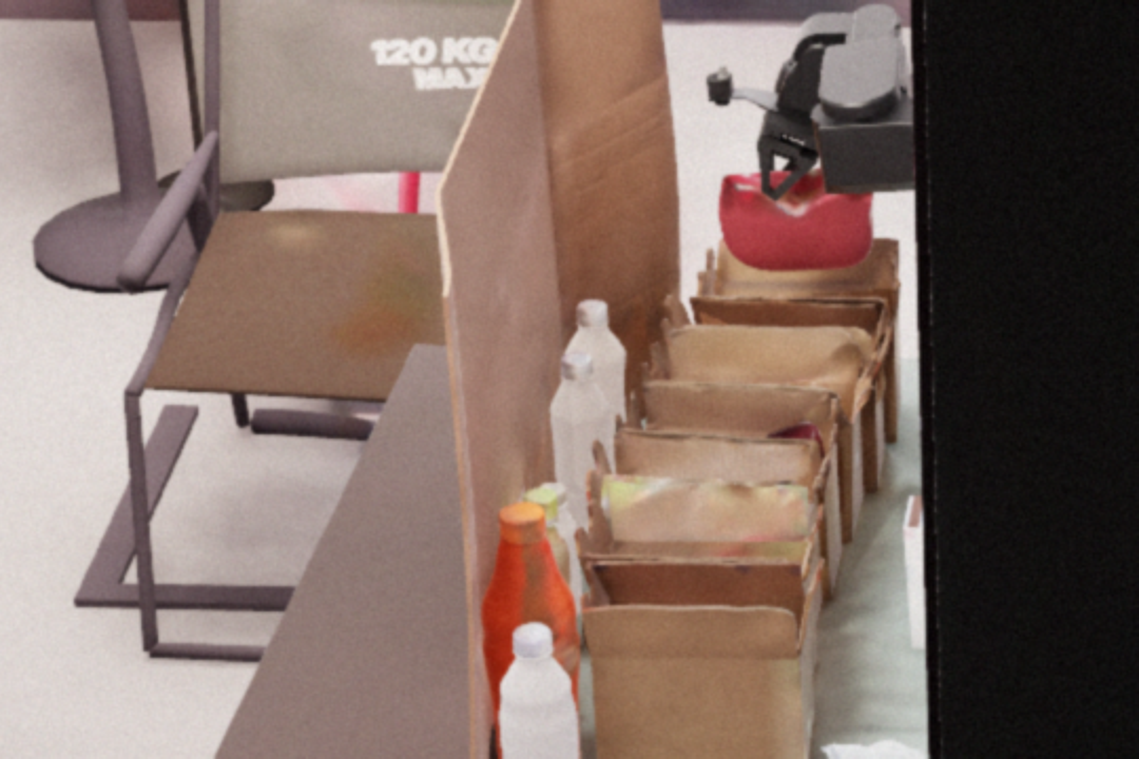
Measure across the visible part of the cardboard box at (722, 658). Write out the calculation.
True size: about 22.1 cm
Opposite edges: (590, 658), (812, 658)
Size in the image = 812 - 590 = 222 px
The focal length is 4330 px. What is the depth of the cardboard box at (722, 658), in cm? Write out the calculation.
Distance from the camera = focal length * true size / size in the image = 4330 * 22.1 / 222 = 431.0 cm
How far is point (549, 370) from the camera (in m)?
4.675
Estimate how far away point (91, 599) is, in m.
5.673
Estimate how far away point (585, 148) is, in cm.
471.5
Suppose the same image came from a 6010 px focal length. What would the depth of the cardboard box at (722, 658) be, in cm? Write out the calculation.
Distance from the camera = focal length * true size / size in the image = 6010 * 22.1 / 222 = 598.3 cm
